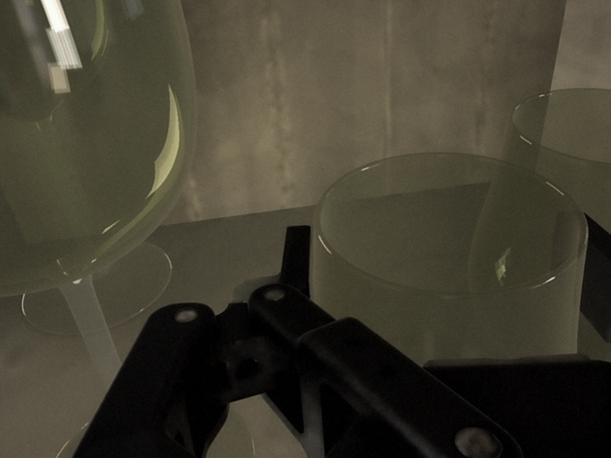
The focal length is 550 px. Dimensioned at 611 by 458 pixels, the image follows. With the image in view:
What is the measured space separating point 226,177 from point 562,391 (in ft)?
0.93

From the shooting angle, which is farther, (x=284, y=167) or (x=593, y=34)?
(x=284, y=167)

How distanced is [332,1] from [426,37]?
0.198ft

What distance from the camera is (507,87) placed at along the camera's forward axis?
34.1cm

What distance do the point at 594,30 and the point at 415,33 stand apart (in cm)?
9.8

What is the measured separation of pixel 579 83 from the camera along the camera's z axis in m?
0.31

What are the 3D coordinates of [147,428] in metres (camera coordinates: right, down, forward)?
(-0.024, 0.031, 0.085)

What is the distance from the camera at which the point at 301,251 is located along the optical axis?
0.467 ft

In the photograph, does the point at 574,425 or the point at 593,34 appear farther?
the point at 593,34

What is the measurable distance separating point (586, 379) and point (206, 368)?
7.3 centimetres

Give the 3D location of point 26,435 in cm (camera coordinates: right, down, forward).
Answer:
(-11.8, 8.7, 23.6)

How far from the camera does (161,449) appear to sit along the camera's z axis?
8.1cm

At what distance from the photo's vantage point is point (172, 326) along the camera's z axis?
11.1cm

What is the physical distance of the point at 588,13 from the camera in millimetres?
296

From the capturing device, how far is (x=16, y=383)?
0.26 metres

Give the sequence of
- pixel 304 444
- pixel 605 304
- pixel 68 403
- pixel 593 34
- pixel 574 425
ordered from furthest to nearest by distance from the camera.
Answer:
pixel 593 34
pixel 68 403
pixel 605 304
pixel 304 444
pixel 574 425

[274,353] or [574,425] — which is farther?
[274,353]

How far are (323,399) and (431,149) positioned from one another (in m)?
0.28

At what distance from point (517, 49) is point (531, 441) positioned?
301mm

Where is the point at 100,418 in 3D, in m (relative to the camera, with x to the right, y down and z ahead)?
(-0.032, 0.030, 0.088)

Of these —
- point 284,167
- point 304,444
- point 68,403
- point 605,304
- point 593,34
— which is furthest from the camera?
point 284,167

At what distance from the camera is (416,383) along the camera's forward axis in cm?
8.4

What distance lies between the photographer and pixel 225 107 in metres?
0.32
